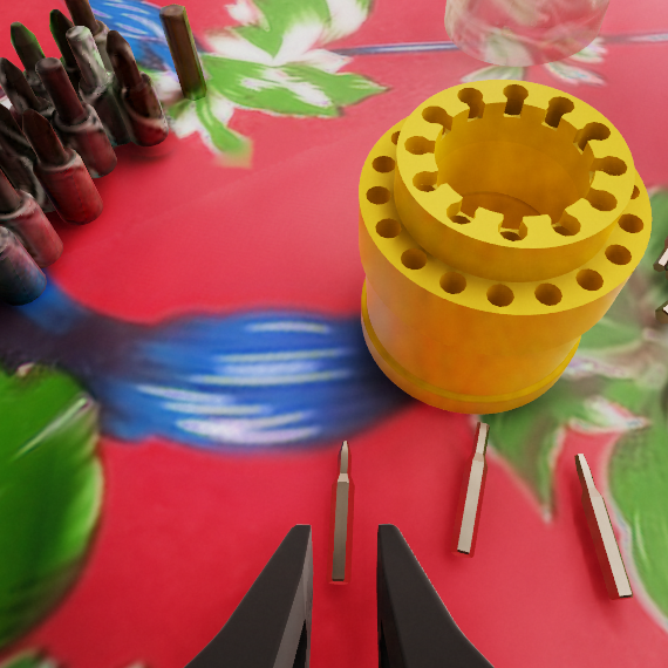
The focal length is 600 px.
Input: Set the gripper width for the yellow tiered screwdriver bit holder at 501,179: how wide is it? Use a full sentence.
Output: The yellow tiered screwdriver bit holder at 501,179 is roughly 5.0 cm across.
